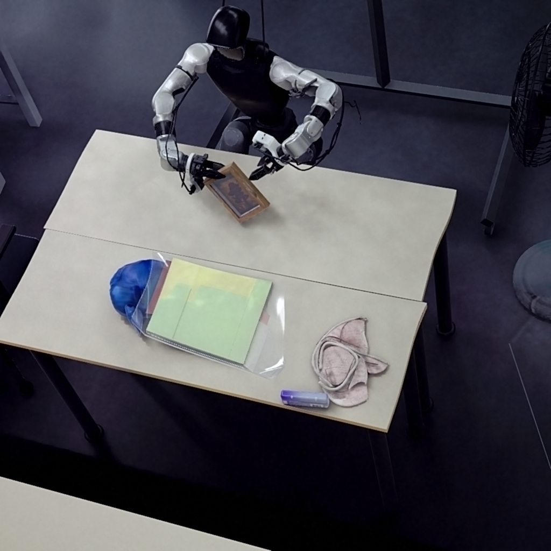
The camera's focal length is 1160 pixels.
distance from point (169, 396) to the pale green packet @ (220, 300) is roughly 89cm
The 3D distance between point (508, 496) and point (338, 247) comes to 101cm.
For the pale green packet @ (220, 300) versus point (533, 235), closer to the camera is the pale green packet @ (220, 300).
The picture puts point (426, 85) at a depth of 452cm.
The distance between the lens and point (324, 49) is 489cm.
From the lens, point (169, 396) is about 409cm away.
